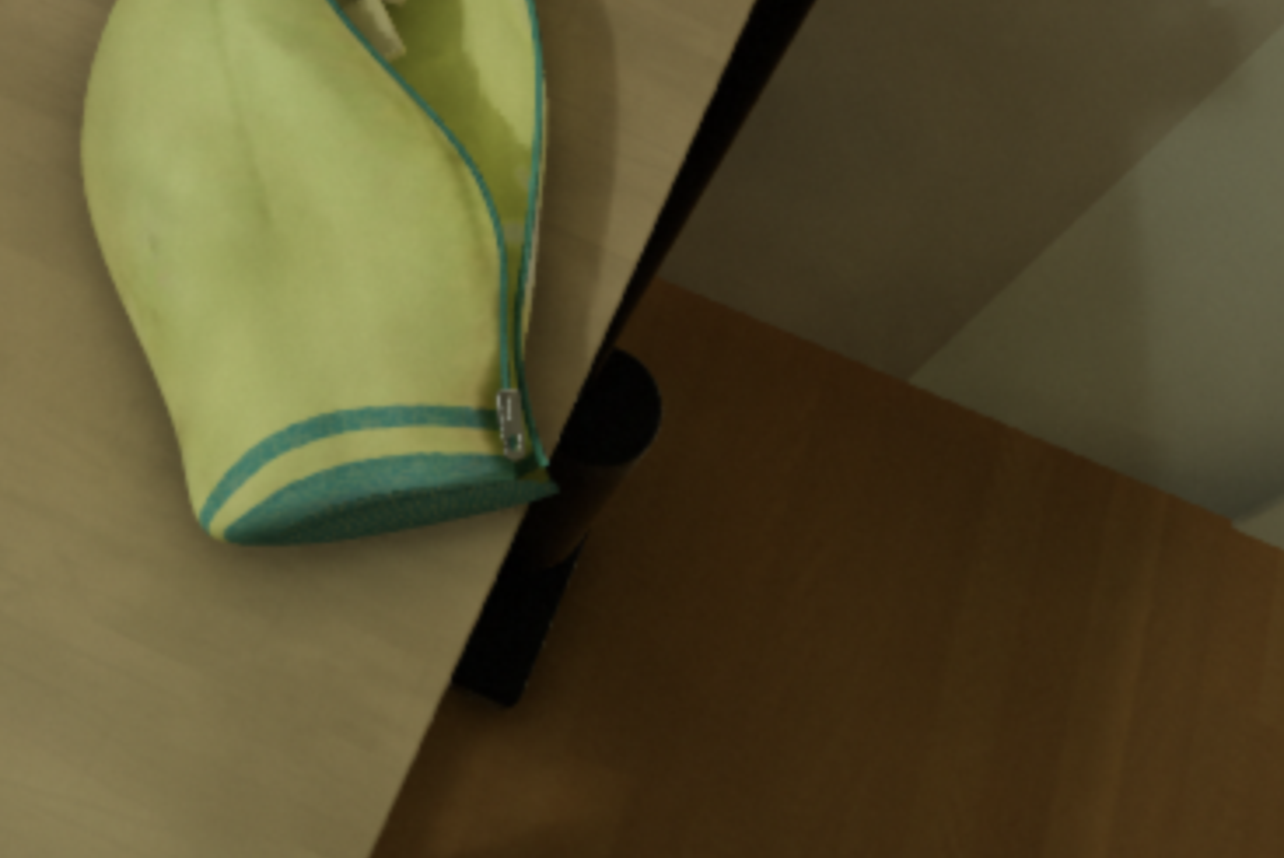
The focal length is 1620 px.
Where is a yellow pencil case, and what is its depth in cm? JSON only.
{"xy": [306, 397], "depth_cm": 36.8}
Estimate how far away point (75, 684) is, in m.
0.37
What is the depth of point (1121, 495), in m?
1.50
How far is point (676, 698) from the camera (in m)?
1.33
